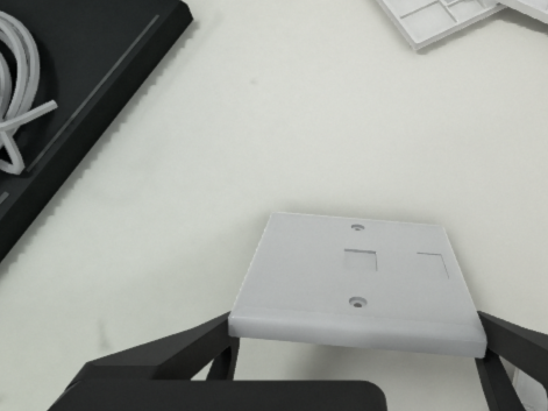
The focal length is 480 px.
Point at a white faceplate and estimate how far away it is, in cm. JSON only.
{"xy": [418, 302], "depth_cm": 17.8}
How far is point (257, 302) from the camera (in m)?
0.171
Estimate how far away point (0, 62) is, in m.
0.258
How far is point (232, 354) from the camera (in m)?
0.172
